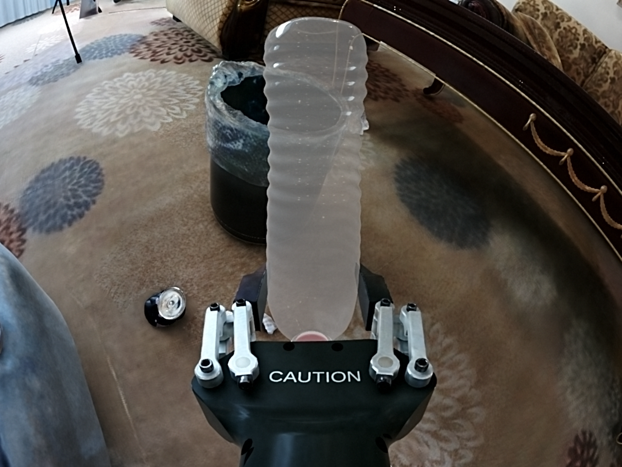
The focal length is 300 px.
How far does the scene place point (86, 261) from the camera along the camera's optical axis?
0.479 metres

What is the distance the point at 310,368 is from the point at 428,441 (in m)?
0.511

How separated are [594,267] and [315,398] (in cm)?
151.6

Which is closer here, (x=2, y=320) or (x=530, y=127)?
(x=2, y=320)

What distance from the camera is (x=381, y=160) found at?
887 mm

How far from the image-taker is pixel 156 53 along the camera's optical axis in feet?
3.441

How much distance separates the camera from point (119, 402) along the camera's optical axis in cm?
36.0

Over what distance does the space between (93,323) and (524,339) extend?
96.5 centimetres

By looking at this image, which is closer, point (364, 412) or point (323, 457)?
point (323, 457)

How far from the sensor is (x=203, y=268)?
1.779ft

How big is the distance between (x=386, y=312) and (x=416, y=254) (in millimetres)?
606

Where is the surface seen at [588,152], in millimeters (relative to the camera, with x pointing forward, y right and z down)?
(419, 575, -169)

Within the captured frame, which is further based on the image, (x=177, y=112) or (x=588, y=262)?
(x=588, y=262)

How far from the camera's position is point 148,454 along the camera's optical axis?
0.325m

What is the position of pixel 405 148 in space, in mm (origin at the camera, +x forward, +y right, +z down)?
(970, 323, -293)

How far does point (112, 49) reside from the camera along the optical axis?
1.030 meters

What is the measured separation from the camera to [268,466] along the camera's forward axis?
61 mm
